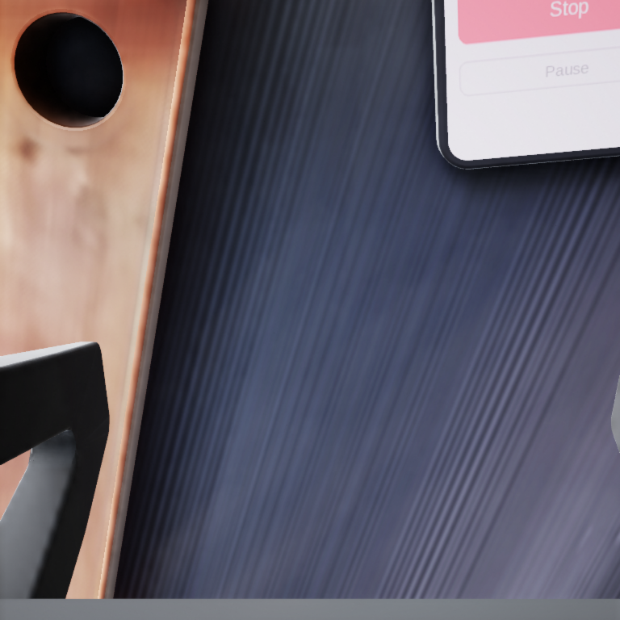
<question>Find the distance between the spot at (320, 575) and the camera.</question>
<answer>11.2in</answer>
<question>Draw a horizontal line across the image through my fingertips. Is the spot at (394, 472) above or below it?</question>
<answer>below</answer>
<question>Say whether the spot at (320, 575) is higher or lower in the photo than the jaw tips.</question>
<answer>lower</answer>
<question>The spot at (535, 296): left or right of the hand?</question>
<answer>right</answer>
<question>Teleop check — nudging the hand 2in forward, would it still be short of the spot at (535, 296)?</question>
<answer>yes</answer>
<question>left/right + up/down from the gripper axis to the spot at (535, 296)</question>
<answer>right: 2.6in / down: 1.6in</answer>
